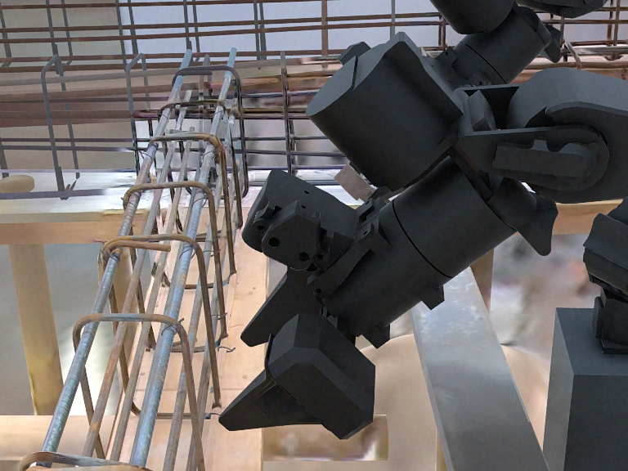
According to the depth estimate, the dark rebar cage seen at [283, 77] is 167.1 cm from the camera.
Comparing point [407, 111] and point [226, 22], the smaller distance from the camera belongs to point [407, 111].
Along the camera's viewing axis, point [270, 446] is 159.2 cm out.
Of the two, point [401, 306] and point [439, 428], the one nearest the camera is point [401, 306].
